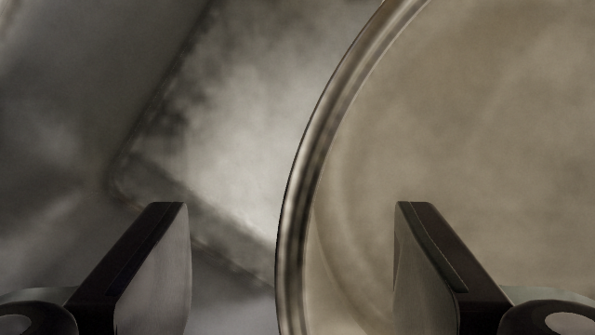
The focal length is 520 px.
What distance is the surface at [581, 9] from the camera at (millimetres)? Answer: It's about 129 mm away.
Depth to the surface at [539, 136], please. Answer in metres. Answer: The camera is 0.137 m from the surface at [539, 136].
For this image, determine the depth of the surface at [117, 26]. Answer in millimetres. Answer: The surface at [117, 26] sits about 92 mm away.
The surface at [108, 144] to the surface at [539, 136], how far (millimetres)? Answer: Roughly 110 mm.
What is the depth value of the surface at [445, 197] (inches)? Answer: Its depth is about 5.6 in.
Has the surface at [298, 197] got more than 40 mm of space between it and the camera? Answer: Yes.
